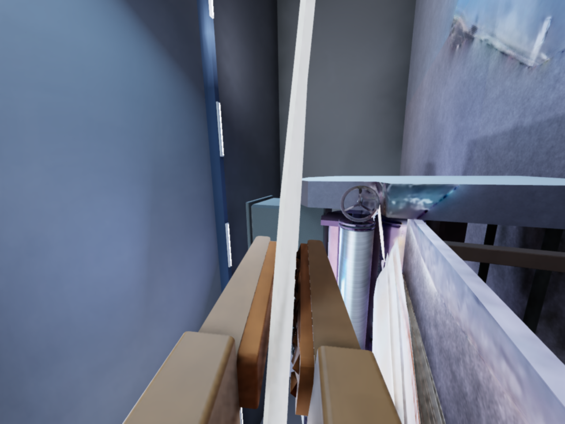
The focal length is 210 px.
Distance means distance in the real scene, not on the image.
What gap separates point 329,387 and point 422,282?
0.885 metres

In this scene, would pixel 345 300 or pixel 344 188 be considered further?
pixel 345 300

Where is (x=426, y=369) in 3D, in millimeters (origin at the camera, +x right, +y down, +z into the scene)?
(388, 425, 559)

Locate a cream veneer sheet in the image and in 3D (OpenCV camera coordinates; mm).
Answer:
[274,394], at (-2, 40, 46)

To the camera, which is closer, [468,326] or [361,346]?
[468,326]

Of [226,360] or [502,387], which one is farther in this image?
[502,387]

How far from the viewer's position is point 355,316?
1.290 metres

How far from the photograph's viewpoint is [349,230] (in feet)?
3.897

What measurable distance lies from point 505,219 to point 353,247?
626 millimetres

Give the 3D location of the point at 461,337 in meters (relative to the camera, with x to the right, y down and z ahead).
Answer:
(0.366, 0.257, 0.425)

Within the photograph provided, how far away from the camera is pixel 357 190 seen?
45.13 inches

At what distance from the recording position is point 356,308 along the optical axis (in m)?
1.278

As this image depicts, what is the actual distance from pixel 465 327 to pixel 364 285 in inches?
34.46

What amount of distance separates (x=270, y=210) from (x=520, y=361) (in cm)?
143.8

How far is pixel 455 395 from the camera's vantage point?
0.432 metres

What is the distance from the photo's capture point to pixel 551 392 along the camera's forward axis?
0.221 meters

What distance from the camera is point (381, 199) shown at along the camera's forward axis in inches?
41.19

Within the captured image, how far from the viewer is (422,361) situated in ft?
1.947
